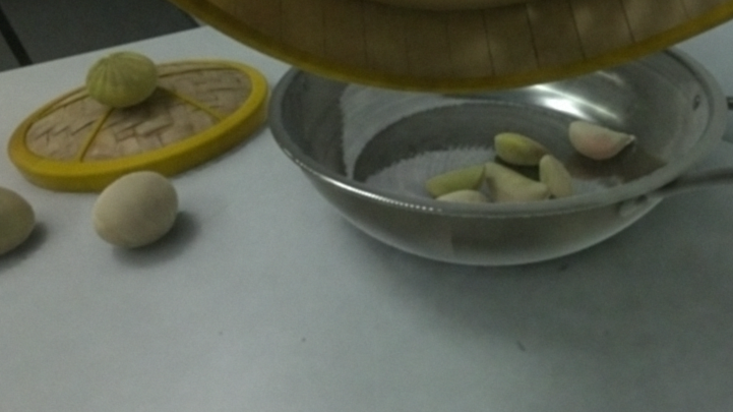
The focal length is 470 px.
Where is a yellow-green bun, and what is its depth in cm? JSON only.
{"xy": [131, 76], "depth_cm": 37.1}
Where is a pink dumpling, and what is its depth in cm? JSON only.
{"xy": [603, 140], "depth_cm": 33.3}
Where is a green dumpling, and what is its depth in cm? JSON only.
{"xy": [518, 150], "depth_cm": 33.3}
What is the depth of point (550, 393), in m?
0.21
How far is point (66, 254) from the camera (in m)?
0.30
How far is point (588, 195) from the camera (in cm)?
20.1
